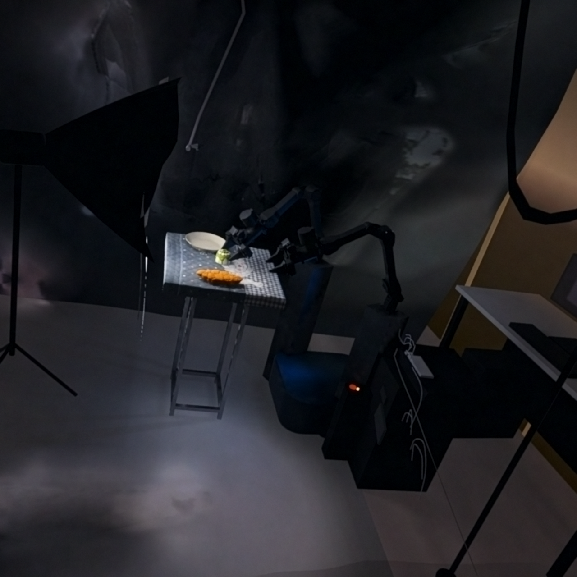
Depth estimate for the orange braided bread near (217, 278), please. (Unit: feet) Answer in a sentence.
Answer: The photo places the orange braided bread near (217, 278) at a depth of 7.2 feet.
Check whether the distance from the camera to the spot at pixel (349, 391) is below 6.2 feet.
Answer: No
How far off is the spot at pixel (318, 222) from whoever took this picture in feet? Answer in a sentence.
Answer: In camera coordinates, the spot at pixel (318, 222) has a depth of 8.5 feet.
